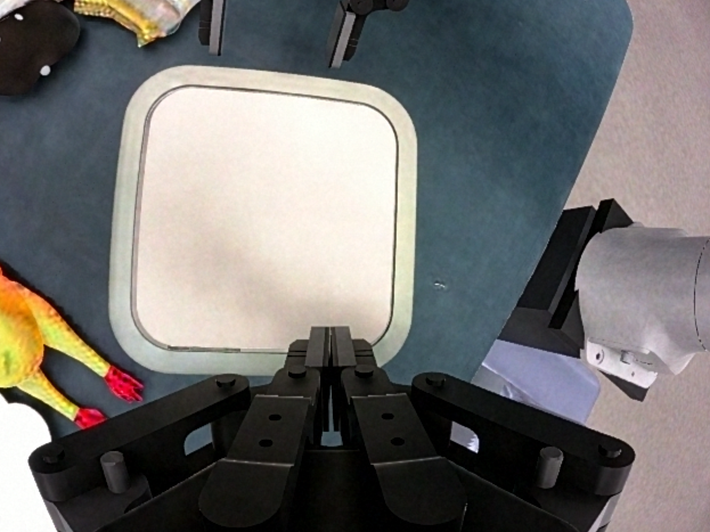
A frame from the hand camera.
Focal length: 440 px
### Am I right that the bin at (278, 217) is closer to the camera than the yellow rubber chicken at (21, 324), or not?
yes

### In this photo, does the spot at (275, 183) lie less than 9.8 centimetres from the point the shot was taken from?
no

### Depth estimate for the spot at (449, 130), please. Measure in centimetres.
roughly 39.3 centimetres

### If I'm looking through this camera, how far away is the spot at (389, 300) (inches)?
roughly 7.9 inches

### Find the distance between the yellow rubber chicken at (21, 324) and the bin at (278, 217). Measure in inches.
roughly 8.5 inches

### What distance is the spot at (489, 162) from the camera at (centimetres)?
roughly 40.6 centimetres

